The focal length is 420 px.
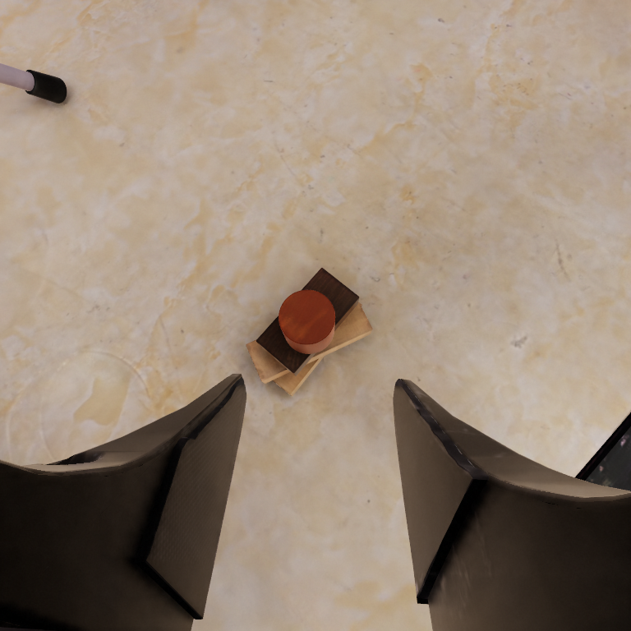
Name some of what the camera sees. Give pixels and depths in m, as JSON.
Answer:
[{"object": "music stand", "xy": [8, 77], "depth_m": 0.309}, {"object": "wooden cylinder", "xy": [303, 313], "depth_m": 0.220}]

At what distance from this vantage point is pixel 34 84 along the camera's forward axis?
324mm

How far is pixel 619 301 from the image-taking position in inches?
11.57

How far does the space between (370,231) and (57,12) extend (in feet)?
1.140

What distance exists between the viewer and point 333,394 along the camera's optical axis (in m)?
0.283

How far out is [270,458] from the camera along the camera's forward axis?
10.77 inches

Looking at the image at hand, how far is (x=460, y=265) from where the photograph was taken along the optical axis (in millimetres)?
304

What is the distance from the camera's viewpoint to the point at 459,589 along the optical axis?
3.34 inches

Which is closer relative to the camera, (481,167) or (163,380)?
(163,380)

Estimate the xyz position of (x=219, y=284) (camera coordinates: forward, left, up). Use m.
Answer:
(0.306, 0.069, 0.022)

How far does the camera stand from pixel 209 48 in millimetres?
362

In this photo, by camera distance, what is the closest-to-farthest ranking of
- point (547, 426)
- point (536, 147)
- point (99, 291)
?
point (547, 426) → point (99, 291) → point (536, 147)

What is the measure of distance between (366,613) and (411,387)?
193 mm

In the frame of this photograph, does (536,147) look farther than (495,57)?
No

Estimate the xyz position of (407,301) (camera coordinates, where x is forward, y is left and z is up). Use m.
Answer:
(0.298, -0.065, 0.010)

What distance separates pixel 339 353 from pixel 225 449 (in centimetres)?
17.3

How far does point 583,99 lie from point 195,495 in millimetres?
403

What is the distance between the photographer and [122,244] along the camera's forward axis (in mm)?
316
